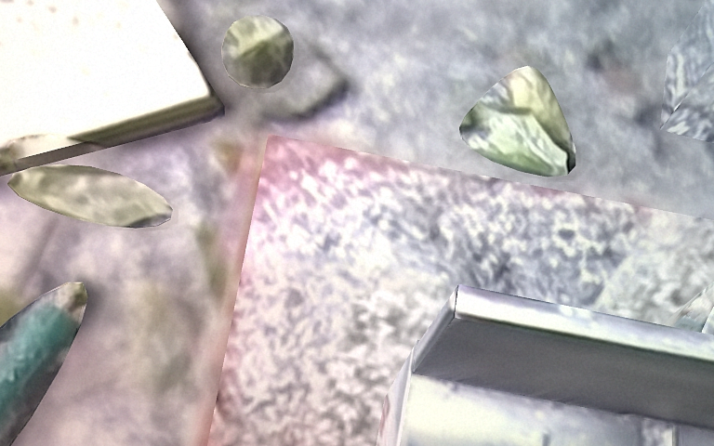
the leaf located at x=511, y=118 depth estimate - 51.2 cm
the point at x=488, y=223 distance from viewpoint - 48.2 cm
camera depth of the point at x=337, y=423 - 43.4 cm
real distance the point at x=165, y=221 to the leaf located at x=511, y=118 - 18.6 cm
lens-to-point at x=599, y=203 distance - 49.4 cm
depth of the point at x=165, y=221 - 47.1 cm
